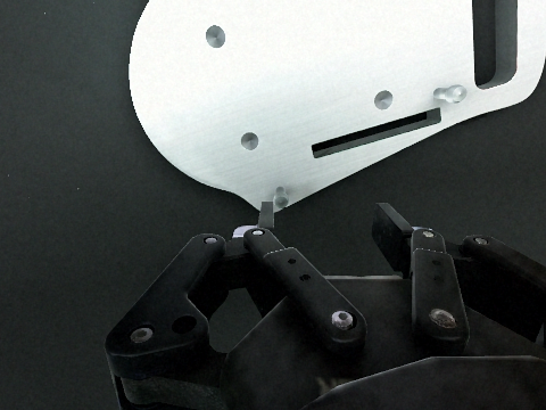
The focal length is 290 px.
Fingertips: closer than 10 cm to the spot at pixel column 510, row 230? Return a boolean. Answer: False
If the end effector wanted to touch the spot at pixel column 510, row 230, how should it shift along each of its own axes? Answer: Right 19.2 cm, down 5.5 cm, forward 8.2 cm
